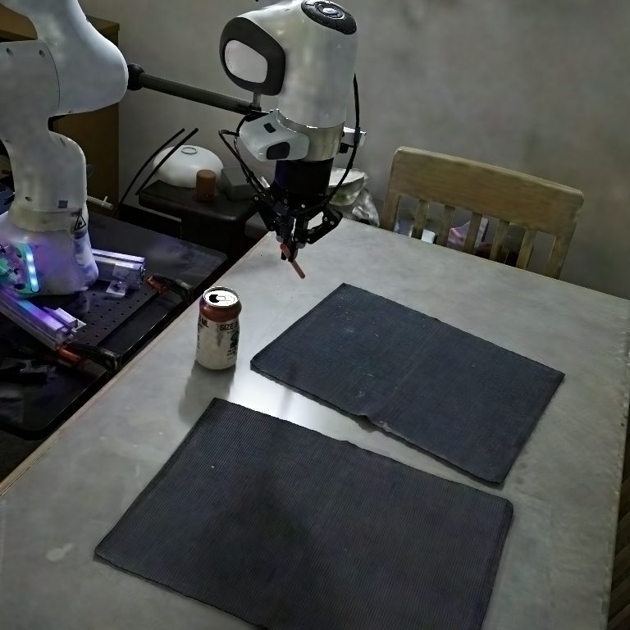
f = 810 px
- Tell me which of the chair at x=407, y=178 and the dark placemat at x=366, y=356 is more distant from the lens.
- The chair.
- Which one's further back, point x=324, y=538 or point x=483, y=195?
- Point x=483, y=195.
- How far away from the viewer does point x=123, y=498 sit, in m?
- 1.03 m.
- what is distance of the small jar at x=209, y=178 to the camera
(in m)
- 2.40 m.
- Please tell me whether point x=585, y=105 or point x=61, y=253 is farther from the camera.
- Point x=585, y=105.
- Is point x=551, y=545 less than 1.9 m away from where the picture was taken?
- Yep.
- What distance is point x=340, y=162 from the camera at, in m?
- 2.65 m.
- What is the distance between point x=324, y=538 and the dark placemat at x=366, y=356, measured point to point, in m?
- 0.40 m.
